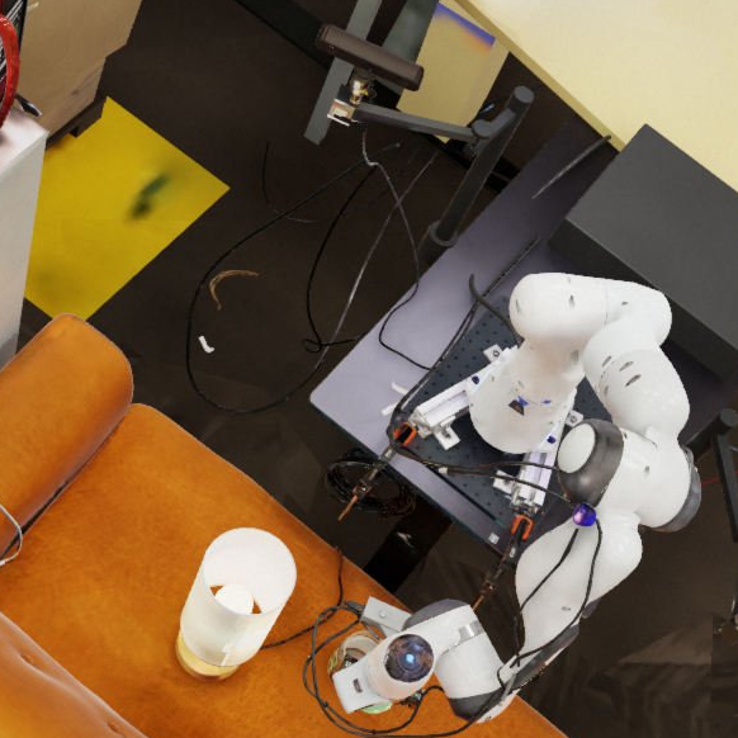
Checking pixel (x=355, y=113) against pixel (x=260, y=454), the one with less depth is pixel (x=355, y=113).
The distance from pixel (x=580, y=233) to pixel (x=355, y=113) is 0.63 metres.
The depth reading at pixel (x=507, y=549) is 2.25 metres.
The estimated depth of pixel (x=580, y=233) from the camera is 2.60 metres.
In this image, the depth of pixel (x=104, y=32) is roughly 2.88 metres.
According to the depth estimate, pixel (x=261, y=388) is 3.20 metres from the camera.
